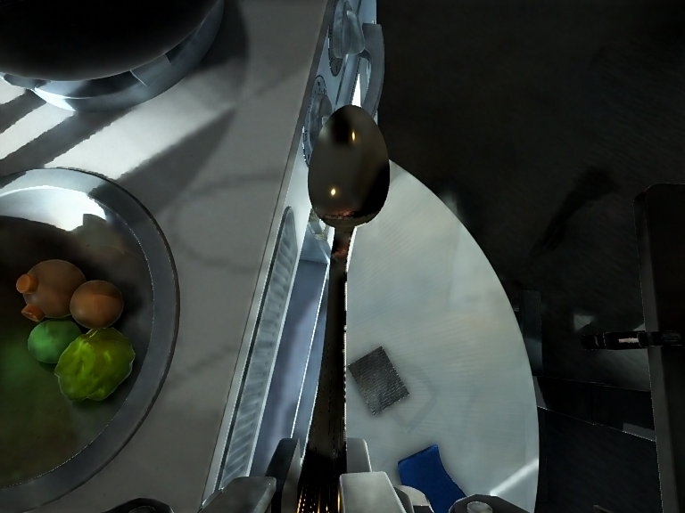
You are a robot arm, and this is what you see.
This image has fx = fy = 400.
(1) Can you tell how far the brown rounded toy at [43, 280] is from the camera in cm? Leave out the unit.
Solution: 22.4
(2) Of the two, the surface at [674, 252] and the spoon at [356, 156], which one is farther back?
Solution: surface at [674, 252]
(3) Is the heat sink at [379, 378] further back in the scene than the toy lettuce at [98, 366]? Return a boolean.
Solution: True
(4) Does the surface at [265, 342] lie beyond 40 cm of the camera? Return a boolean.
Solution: False
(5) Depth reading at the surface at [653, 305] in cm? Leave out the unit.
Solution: 45.6
